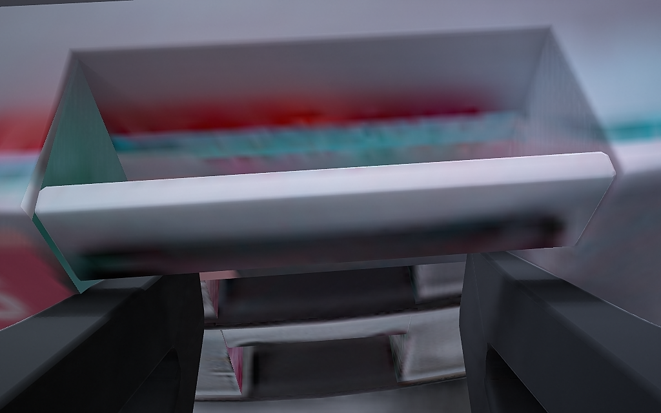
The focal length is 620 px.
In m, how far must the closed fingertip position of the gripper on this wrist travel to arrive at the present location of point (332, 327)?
0.075

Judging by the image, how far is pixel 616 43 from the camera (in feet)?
0.201

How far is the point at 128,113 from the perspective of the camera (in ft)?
0.222

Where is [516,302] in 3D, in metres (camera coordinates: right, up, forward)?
(0.019, -0.010, 0.063)

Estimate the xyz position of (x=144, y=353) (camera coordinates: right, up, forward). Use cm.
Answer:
(-1.8, -1.5, 6.2)

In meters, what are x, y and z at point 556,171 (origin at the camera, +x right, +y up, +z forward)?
(0.019, 0.003, 0.052)

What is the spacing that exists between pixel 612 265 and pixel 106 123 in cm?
5.6

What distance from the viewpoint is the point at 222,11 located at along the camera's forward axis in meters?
0.064

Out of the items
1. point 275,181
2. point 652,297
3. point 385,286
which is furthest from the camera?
point 385,286

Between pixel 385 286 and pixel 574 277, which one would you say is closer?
pixel 574 277

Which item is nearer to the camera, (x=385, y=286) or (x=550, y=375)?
(x=550, y=375)

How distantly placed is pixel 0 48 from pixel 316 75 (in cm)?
3.1

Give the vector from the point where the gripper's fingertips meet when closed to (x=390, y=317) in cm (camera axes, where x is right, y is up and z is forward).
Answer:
(1.5, -1.7, 6.7)

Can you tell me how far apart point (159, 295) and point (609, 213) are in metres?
0.045

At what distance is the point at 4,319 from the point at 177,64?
3.1 centimetres

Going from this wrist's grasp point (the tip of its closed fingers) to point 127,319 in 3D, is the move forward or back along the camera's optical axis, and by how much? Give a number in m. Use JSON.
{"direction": "back", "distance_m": 0.030}

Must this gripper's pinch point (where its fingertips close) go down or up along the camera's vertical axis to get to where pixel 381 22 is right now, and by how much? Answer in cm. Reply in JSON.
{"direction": "up", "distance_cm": 2.9}

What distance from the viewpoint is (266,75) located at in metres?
0.065

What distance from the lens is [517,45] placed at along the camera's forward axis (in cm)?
6.5

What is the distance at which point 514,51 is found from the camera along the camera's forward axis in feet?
0.214

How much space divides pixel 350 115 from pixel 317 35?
11 millimetres

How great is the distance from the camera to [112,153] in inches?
2.80

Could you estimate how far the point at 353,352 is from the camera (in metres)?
0.201

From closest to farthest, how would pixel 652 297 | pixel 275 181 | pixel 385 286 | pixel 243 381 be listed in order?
pixel 275 181
pixel 652 297
pixel 385 286
pixel 243 381

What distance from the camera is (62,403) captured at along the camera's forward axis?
45 millimetres
